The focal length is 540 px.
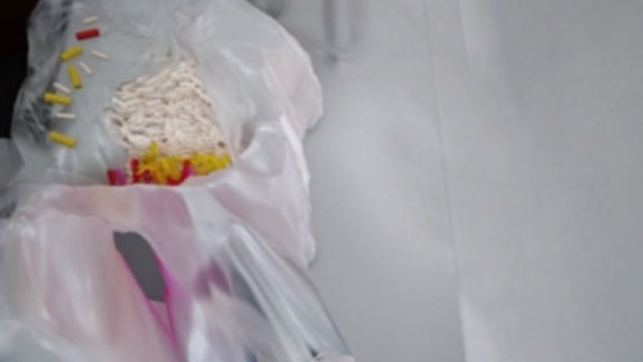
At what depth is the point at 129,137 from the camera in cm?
102.1

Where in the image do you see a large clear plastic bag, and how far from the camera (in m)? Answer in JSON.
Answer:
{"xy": [246, 77], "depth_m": 0.939}

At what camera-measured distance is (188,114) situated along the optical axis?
108.8cm

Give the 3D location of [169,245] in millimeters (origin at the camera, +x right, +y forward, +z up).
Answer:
(-220, 762, -93)

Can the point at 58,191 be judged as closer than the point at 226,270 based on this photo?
No

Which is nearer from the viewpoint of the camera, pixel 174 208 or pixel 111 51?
pixel 174 208

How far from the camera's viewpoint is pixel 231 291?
2.477ft

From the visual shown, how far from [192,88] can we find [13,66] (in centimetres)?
54.5

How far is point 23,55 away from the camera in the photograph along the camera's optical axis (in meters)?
1.362

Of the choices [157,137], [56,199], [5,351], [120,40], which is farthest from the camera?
[120,40]

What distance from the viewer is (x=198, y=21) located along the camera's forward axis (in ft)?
3.461

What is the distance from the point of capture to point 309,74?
1.135 metres

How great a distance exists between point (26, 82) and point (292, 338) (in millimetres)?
693

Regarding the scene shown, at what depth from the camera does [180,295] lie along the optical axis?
75.1 cm

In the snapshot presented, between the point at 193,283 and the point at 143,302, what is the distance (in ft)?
0.255

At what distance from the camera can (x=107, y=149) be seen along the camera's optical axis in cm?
99.8

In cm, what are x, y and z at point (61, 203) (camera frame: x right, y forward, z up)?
(-40.4, 81.6, -3.4)

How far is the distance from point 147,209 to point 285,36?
1.549 ft
